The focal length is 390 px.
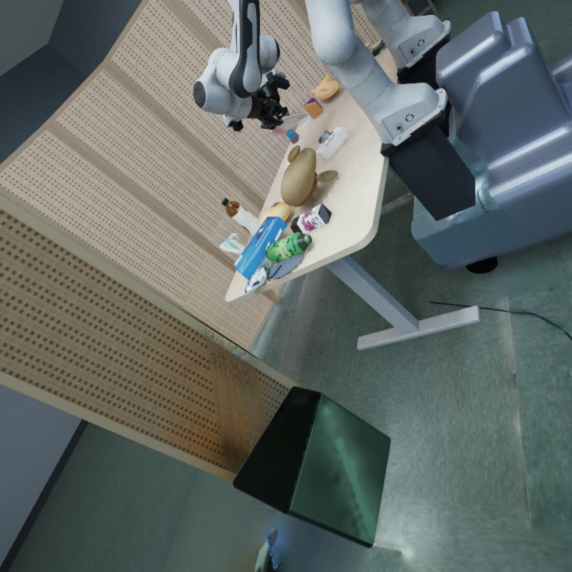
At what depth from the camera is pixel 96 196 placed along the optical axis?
82.72 inches

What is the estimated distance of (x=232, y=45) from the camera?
136.8 centimetres

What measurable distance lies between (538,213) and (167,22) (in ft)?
6.704

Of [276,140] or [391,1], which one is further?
[276,140]

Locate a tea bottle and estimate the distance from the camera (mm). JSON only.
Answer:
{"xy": [246, 217], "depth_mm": 1589}

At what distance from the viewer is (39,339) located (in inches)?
45.56

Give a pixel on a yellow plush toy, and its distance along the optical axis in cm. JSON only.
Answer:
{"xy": [325, 86], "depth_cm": 195.8}

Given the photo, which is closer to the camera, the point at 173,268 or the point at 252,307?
the point at 173,268

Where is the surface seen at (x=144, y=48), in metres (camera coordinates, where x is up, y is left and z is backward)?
(1.318, 0.784, -2.159)

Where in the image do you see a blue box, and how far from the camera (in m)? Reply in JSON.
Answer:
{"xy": [275, 229], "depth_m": 1.334}

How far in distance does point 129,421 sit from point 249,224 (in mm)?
855

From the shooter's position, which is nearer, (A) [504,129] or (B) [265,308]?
(A) [504,129]

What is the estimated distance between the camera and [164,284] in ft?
7.336

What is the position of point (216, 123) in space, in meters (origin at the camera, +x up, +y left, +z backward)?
(1.009, 0.432, -2.410)

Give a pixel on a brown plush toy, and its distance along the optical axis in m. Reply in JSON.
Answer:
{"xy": [301, 169], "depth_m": 1.270}

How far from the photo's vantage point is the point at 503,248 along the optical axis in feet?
4.657

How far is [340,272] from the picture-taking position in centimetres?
149.1

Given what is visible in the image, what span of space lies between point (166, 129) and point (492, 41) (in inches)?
73.03

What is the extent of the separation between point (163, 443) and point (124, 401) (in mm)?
216

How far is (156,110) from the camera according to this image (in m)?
2.352

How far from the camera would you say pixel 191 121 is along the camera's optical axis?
2399mm
